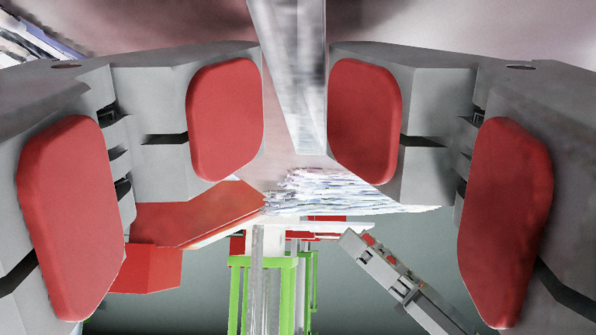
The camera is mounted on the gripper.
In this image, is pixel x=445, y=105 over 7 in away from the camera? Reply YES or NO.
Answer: NO
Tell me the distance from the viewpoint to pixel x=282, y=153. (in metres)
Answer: 0.306 m
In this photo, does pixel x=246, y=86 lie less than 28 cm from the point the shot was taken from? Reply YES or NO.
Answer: YES
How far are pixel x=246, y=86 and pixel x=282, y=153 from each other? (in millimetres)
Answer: 191 mm
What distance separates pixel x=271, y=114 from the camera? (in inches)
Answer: 8.5 in
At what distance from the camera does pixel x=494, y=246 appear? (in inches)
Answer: 2.5 in
